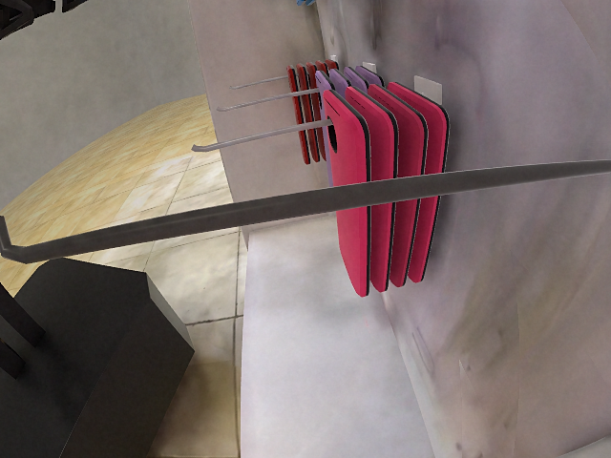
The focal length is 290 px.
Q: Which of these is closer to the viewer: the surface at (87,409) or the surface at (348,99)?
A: the surface at (348,99)
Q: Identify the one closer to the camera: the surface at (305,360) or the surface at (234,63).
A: the surface at (305,360)
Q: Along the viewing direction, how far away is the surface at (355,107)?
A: approx. 17.0 cm
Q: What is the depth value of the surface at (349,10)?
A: approx. 25.8 cm
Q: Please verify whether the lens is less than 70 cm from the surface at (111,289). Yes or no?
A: yes
